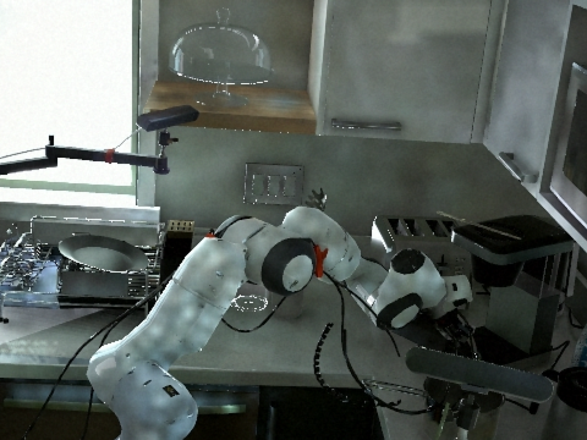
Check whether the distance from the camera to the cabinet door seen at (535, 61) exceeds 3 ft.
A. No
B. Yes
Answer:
B.
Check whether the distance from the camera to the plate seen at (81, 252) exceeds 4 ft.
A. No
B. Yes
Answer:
B.
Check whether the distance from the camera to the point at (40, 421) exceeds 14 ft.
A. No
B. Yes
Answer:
A.
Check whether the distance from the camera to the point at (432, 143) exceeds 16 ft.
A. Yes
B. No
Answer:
B.
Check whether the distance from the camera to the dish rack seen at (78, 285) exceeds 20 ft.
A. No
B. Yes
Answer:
A.
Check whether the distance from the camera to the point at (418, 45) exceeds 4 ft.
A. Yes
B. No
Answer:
A.
